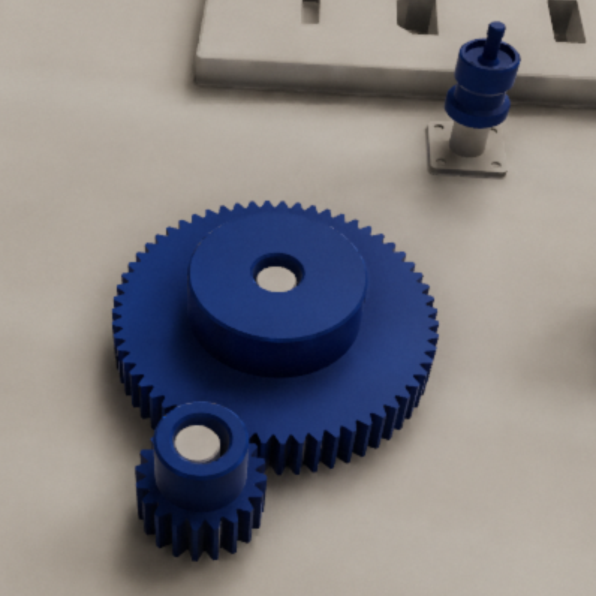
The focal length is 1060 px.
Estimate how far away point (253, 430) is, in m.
0.19
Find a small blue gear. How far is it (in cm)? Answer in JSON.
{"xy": [192, 490], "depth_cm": 17.0}
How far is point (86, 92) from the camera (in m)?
0.27
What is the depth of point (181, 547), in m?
0.18
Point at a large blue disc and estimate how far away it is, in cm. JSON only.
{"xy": [328, 345], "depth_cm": 19.0}
